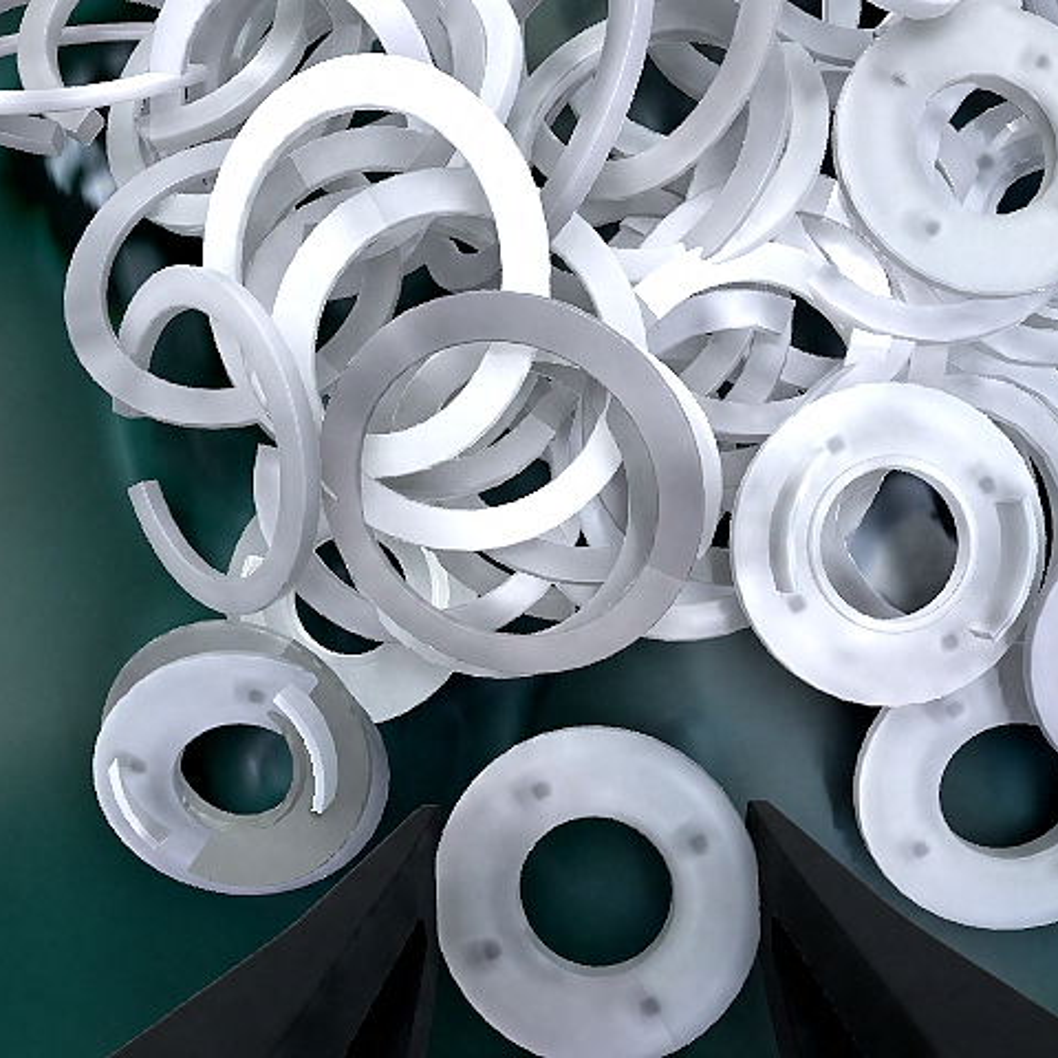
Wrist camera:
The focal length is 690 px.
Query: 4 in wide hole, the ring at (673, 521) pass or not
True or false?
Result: true
